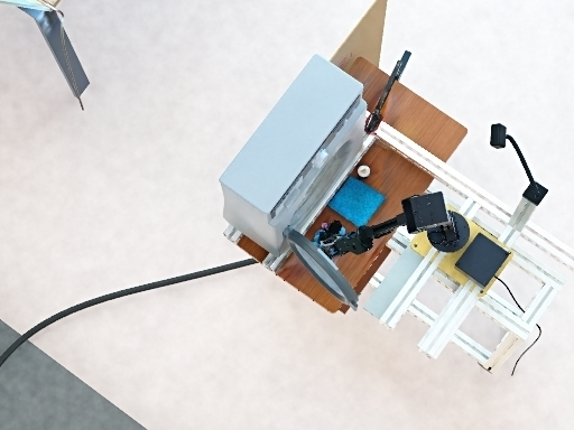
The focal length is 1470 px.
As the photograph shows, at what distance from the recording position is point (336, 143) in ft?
10.890

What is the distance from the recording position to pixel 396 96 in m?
3.734

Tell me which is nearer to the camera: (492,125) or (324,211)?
(492,125)

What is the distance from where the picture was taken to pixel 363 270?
362.9 cm

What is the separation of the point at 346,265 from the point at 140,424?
99.3cm

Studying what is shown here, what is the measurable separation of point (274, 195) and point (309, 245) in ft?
0.627

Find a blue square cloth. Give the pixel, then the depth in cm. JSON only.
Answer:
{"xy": [357, 199], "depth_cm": 366.4}

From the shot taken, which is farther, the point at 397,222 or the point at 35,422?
the point at 35,422

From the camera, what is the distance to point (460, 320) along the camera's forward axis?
3.564m

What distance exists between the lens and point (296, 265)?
3635 millimetres

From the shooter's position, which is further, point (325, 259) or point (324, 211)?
point (324, 211)

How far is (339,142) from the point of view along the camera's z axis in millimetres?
3322

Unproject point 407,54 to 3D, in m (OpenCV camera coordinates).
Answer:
(0.313, -0.418, 3.807)

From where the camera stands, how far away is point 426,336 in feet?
11.667

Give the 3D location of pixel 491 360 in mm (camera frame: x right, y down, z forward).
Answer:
(569, 403, 4072)

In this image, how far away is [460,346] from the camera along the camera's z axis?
4.200 metres

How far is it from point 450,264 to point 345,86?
59.7 centimetres

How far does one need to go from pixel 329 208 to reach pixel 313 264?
0.228 metres

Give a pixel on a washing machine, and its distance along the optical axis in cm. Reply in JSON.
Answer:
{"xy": [265, 175], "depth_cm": 320.3}
